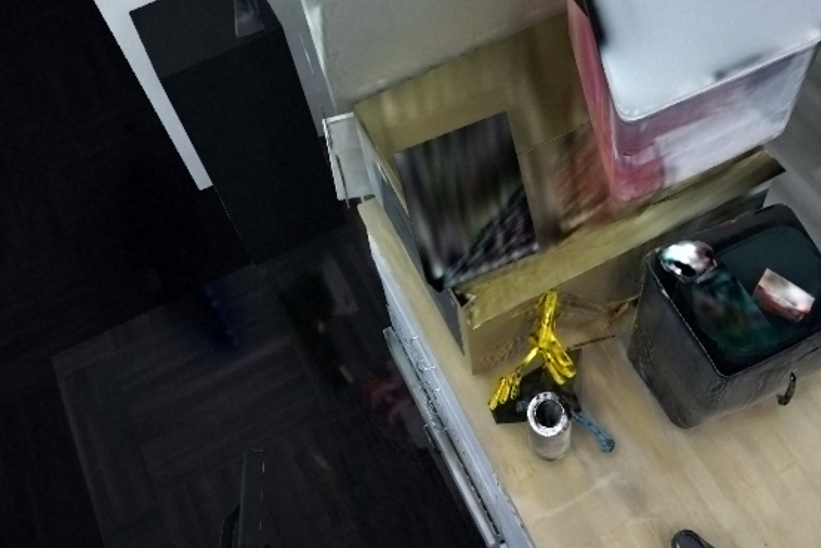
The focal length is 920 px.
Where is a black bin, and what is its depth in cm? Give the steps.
Position in the image: (685, 349)
Opposite edges: (703, 230), (765, 399)
Size in pixels = √((765 - 703)² + (399 - 230)²) = 180 px
Physical size ≈ 36.9 cm
Depth = focal length · physical size / size in pixels = 920 · 36.9 / 180 = 188.6 cm
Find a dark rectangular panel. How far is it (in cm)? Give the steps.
Position in the image: (490, 232)
Opposite edges: (409, 217), (523, 188)
Size in pixels = √((523 - 409)² + (217 - 188)²) = 118 px
Physical size ≈ 25.5 cm
Depth = focal length · physical size / size in pixels = 920 · 25.5 / 118 = 198.8 cm
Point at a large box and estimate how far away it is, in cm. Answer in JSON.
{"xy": [490, 309], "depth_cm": 185.8}
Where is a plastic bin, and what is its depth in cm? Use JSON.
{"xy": [697, 0], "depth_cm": 182.5}
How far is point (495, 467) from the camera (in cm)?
202.9
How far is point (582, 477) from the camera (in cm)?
199.3
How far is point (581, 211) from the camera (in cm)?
195.7
